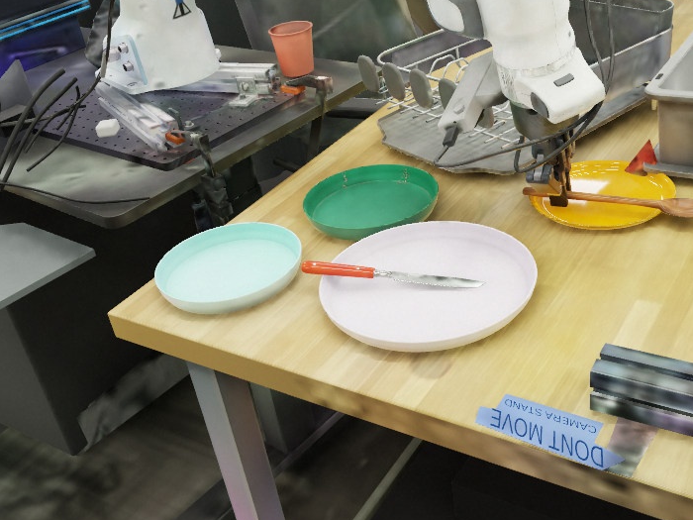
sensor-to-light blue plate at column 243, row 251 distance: 109 cm.
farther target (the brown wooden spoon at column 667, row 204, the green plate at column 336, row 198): The green plate.
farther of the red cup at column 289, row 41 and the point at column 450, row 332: The red cup at column 289, row 41.
